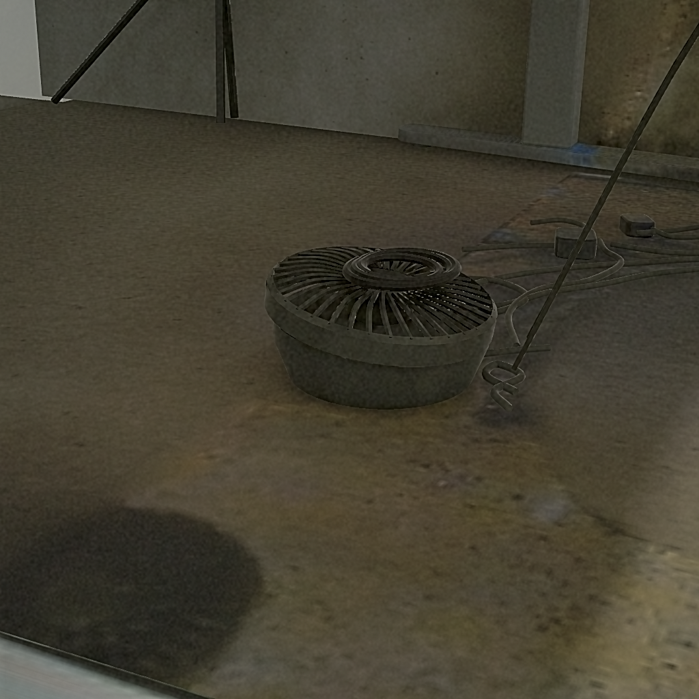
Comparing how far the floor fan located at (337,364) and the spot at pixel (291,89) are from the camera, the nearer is the floor fan located at (337,364).
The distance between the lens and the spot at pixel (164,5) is 2.1 m.
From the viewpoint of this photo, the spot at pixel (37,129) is 2.0 m away.
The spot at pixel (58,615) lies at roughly 0.7 m from the camera.
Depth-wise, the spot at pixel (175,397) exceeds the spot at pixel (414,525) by 0.2 m.
